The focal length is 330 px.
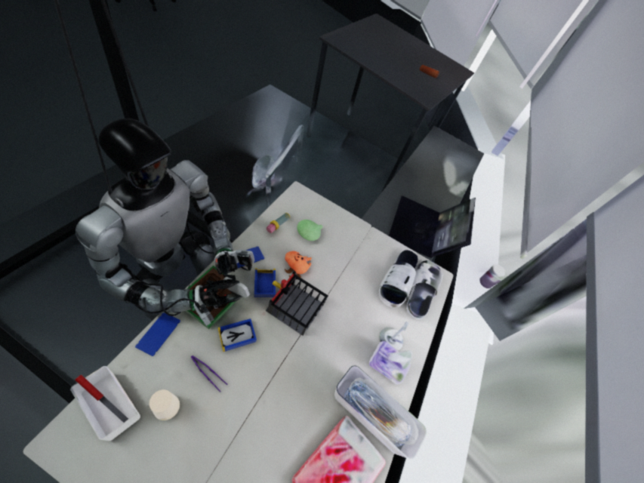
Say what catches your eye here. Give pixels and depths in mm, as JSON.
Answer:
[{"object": "purple tissue pack", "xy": [385, 359], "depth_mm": 999}, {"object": "jail", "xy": [303, 310], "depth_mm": 1111}]

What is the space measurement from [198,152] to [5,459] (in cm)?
201.4

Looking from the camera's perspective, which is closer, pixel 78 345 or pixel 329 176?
pixel 78 345

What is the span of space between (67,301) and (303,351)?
1.455 m

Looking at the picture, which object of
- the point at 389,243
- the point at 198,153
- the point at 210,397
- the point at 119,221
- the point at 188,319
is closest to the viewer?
the point at 119,221

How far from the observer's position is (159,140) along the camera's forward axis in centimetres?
75.0

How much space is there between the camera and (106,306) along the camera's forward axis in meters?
1.782

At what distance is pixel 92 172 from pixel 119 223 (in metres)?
1.822

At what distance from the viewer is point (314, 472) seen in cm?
83.3

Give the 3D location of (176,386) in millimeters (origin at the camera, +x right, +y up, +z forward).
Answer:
(-396, -397, 911)

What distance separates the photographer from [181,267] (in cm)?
199.4

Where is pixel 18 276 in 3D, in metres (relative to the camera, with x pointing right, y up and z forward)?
(-1.584, -0.185, 1.781)

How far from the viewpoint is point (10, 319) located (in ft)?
5.436

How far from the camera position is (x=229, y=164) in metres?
2.578

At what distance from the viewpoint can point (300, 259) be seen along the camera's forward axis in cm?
117.8

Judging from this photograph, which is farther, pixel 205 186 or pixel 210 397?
pixel 205 186

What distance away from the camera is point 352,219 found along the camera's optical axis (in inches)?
55.29

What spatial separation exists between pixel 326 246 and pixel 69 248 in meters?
1.584
